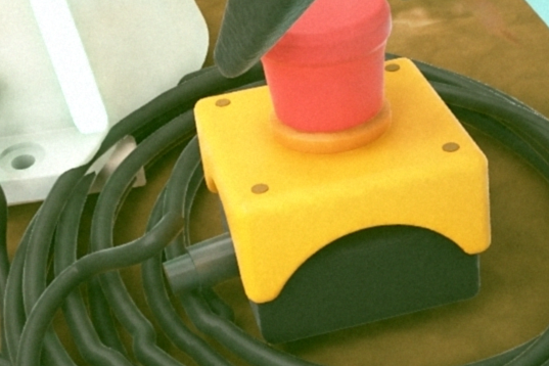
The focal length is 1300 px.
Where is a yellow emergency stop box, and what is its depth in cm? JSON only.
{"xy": [366, 184], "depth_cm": 36.6}
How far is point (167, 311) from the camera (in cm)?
40.6
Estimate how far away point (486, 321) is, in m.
0.40
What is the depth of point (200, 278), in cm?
39.6
